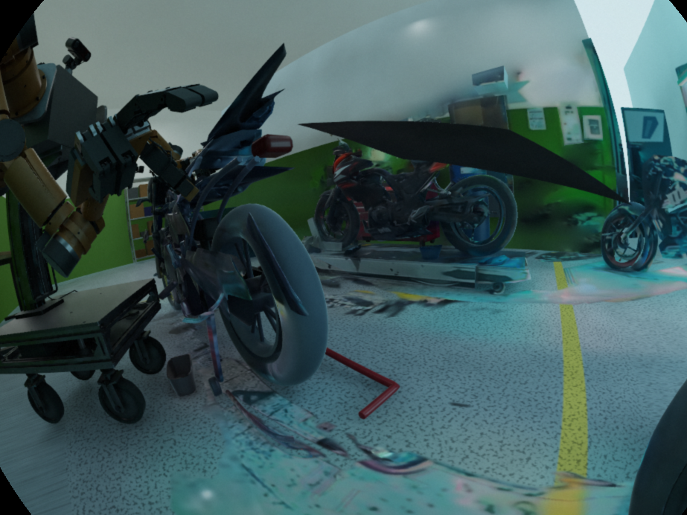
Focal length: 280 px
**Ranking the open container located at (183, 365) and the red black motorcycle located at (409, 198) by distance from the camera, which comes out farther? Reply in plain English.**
The red black motorcycle sits farther back.

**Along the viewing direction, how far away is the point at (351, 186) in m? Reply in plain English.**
About 2.285 m.

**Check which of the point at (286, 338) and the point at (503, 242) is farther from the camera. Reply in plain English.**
The point at (503, 242) is farther.

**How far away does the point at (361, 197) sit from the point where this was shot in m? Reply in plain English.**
It's roughly 2.309 m from the lens.

